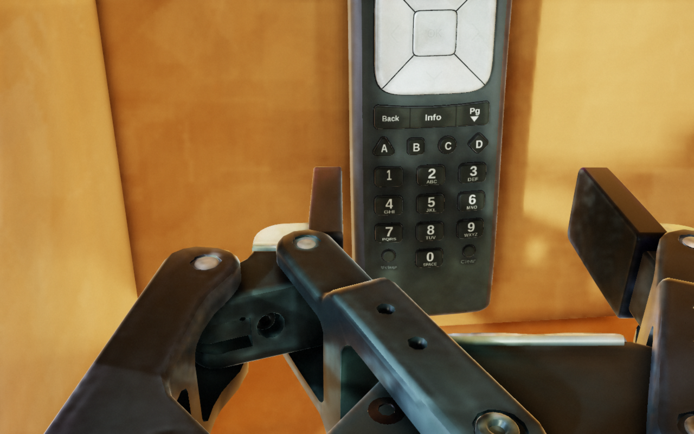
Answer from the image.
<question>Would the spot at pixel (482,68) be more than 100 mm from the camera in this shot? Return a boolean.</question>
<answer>true</answer>
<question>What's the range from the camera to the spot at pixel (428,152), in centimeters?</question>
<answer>about 19.5 cm</answer>
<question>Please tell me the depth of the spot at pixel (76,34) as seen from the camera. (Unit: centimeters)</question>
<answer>about 17.3 cm</answer>
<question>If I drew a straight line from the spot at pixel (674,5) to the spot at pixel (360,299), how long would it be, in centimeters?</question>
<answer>about 17.5 cm</answer>
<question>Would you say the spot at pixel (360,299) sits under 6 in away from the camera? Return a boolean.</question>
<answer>true</answer>
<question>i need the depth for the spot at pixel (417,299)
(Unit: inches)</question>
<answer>about 8.4 in</answer>
